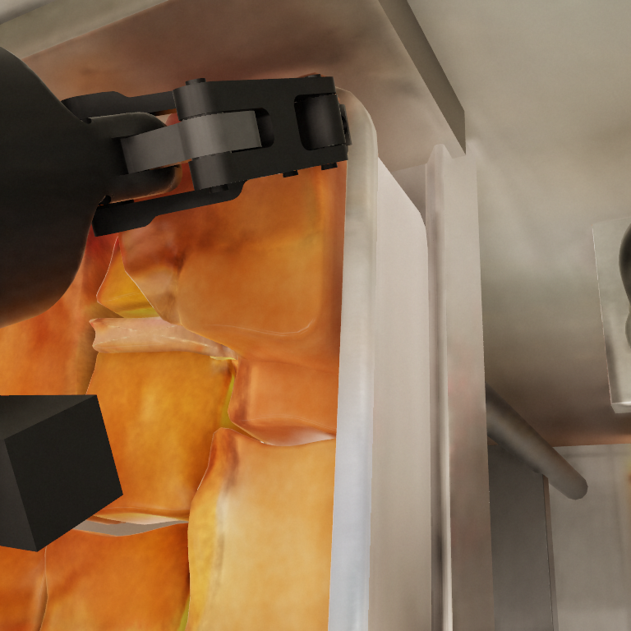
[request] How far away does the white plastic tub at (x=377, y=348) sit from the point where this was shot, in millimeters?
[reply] 268 mm
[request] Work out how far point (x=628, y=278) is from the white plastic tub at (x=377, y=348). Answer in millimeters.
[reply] 138 mm
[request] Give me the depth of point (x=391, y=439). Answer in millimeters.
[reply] 268 mm
